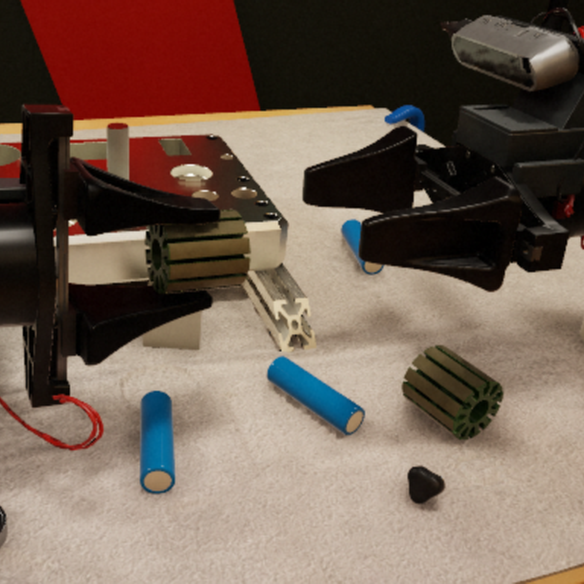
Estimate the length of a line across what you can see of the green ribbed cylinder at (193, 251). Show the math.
Real size ≈ 5.5 cm
Endpoints: (146, 257), (249, 246)
Apparent size = √((249 − 146)² + (257 − 246)²) = 104 px
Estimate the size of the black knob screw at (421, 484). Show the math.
Real size ≈ 1.9 cm
Endpoints: (409, 486), (445, 482)
Apparent size = √((445 − 409)² + (486 − 482)²) = 36 px
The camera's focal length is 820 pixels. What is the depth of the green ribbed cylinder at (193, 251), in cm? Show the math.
Distance = focal length × real size ÷ apparent size = 820 × 5.5 ÷ 104 = 43.4 cm
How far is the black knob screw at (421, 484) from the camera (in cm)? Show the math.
Distance = focal length × real size ÷ apparent size = 820 × 1.9 ÷ 36 = 43.3 cm
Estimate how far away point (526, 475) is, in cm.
45.5
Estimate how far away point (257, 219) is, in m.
0.573
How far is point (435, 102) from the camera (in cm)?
148.2
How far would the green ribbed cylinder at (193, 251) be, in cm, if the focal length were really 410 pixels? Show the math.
Distance = focal length × real size ÷ apparent size = 410 × 5.5 ÷ 104 = 21.7 cm
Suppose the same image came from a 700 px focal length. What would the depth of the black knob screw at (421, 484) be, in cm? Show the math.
Distance = focal length × real size ÷ apparent size = 700 × 1.9 ÷ 36 = 36.9 cm
